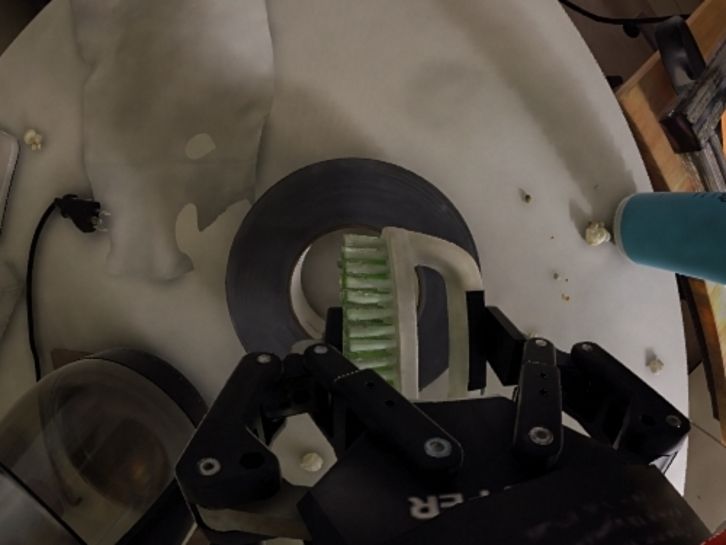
is the surface at 474,480 further away than 98 mm from cam
Options: Yes | No

No

How far is the black power cord at pixel 73,207 away from the off-white sheet at pixel 141,116?
Options: 164 mm | 90 mm

90 mm

Measure how far the blue white bottle at pixel 723,243 and the surface at 551,369 are from each other.
Options: 171 mm | 85 mm

171 mm

I need to know: is the black power cord at pixel 73,207 nearer the camera than the blue white bottle at pixel 723,243 is?
Options: Yes | No

No

Need depth of the off-white sheet at pixel 141,116 from the camera.
Options: 219 mm | 431 mm

219 mm

Let me know how far beyond the surface at 551,369 the surface at 638,301 sits along the viewing direction.
Options: 177 mm | 381 mm | 82 mm

177 mm

